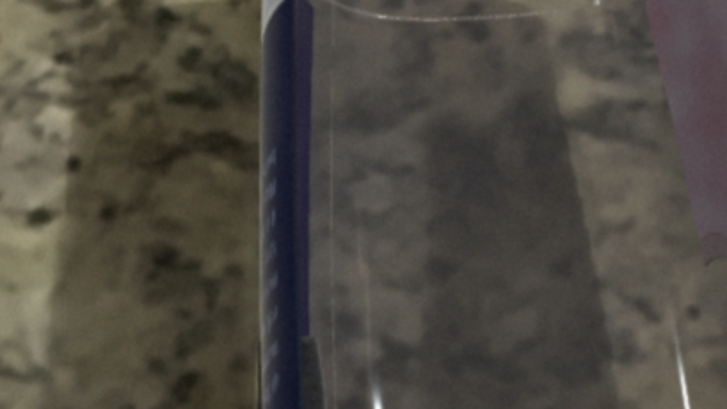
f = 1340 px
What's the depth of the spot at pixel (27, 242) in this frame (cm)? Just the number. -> 20.3
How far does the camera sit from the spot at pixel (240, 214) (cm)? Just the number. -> 20.8
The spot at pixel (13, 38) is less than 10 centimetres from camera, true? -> No.
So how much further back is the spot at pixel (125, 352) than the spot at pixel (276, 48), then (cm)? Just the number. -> 4.4
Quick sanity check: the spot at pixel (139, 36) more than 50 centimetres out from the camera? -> No.
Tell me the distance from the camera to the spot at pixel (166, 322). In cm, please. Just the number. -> 19.8
